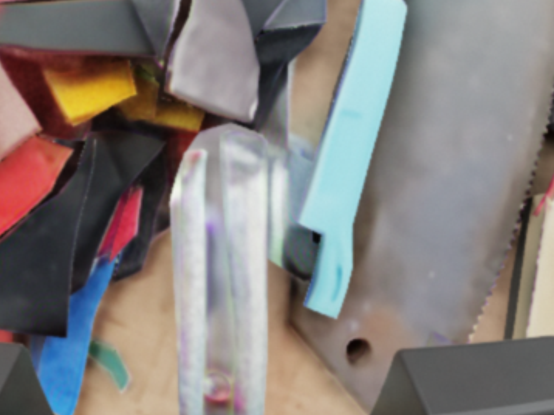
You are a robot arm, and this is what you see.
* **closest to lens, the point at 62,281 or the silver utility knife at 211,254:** silver utility knife at 211,254
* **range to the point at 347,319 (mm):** 226
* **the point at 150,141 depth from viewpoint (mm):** 211
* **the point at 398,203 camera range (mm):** 227
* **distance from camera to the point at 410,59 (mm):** 226
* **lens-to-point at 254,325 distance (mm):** 149
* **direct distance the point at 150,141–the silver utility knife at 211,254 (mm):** 72
